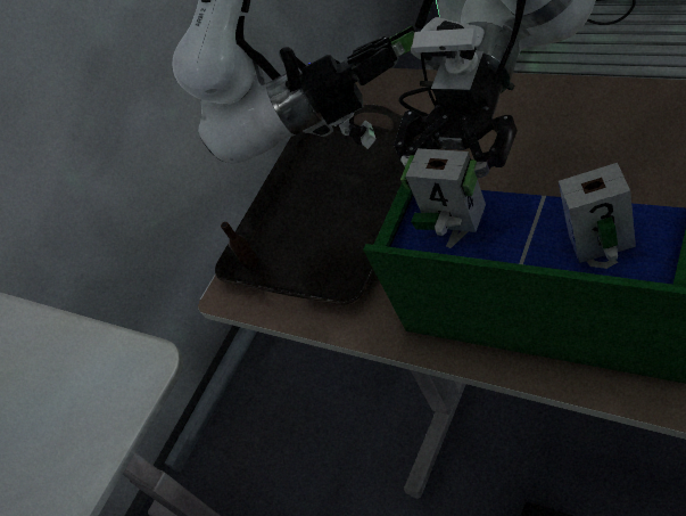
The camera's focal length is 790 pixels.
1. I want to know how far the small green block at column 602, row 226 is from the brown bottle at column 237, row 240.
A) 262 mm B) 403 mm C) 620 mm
C
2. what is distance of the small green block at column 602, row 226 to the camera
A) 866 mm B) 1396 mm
A
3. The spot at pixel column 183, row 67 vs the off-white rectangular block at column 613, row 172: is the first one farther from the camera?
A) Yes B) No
A
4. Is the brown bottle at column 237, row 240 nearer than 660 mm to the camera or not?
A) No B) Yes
A
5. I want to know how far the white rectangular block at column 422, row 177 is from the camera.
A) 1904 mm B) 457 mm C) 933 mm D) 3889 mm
C
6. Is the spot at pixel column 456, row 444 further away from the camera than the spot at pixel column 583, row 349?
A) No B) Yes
B
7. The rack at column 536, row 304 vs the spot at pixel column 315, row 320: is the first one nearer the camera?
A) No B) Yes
B
